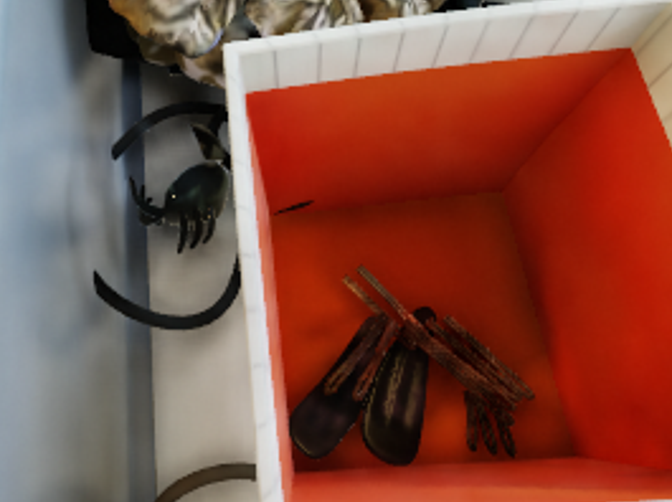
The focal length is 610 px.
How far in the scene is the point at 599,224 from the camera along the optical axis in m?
0.134

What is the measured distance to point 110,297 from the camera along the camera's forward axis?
152 millimetres

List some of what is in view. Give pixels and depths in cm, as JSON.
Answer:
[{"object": "dark snap clip", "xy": [325, 422], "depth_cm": 16.1}, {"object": "square open container", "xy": [607, 216], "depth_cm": 13.0}]

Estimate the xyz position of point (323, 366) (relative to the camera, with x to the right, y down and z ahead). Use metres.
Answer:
(-0.006, 0.028, 0.169)

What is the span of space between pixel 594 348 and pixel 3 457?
0.121m

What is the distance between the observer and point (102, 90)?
0.559 ft

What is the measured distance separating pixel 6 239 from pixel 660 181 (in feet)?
0.394

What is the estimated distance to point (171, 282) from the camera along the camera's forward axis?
17.4cm

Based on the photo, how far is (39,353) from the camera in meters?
0.123

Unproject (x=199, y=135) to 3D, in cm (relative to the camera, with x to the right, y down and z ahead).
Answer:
(-3.9, -3.2, 16.0)

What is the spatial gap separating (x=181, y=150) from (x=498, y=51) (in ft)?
0.358

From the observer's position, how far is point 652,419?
5.16 inches

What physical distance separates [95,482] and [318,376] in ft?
0.197

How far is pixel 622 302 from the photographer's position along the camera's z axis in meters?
0.132

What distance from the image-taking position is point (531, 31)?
0.102 meters
